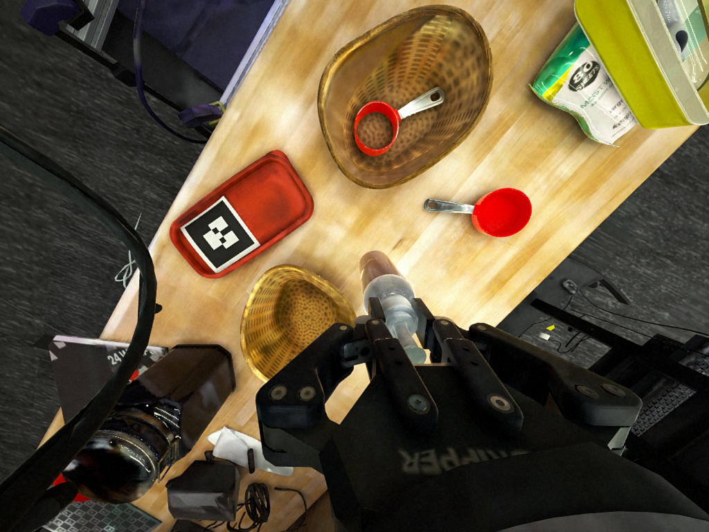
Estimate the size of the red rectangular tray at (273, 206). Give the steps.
Physical span: about 24.3 cm
Edges: (183, 257), (301, 178)
Span in pixels = sqrt((301 - 183)^2 + (257 - 178)^2) = 142 px
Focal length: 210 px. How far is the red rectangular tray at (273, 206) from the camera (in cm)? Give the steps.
Depth = focal length * physical span / span in pixels = 210 * 24.3 / 142 = 35.9 cm
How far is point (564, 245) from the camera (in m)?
0.373
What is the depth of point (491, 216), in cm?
35.0
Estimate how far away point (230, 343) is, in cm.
41.1
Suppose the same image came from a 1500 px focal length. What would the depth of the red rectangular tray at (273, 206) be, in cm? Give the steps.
Depth = focal length * physical span / span in pixels = 1500 * 24.3 / 142 = 256.7 cm
